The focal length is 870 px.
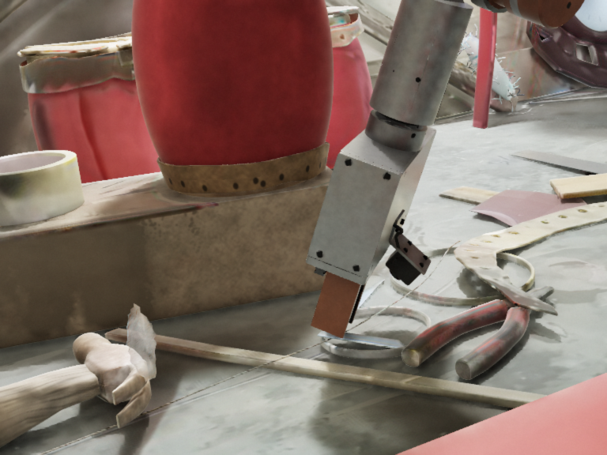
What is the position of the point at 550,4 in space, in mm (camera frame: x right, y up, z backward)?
(146, 132, -518)

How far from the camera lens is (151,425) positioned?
60.4 centimetres

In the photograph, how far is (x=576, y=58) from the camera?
64.35 inches

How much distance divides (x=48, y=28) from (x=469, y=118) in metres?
0.735

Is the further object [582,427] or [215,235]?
[215,235]

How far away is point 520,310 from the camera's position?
68.5cm

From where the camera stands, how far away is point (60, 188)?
2.510 ft

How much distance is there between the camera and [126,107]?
1023 mm

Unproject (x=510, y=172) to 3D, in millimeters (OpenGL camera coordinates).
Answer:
(274, 73, -1160)

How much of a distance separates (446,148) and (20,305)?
0.770 metres

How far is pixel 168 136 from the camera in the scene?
76.1cm

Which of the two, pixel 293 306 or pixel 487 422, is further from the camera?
pixel 293 306

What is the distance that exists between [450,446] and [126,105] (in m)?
0.810

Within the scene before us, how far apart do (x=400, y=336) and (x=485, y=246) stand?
0.588 ft

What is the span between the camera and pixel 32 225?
748 mm

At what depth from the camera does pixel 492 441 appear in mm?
284

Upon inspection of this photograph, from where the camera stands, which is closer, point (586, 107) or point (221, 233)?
point (221, 233)
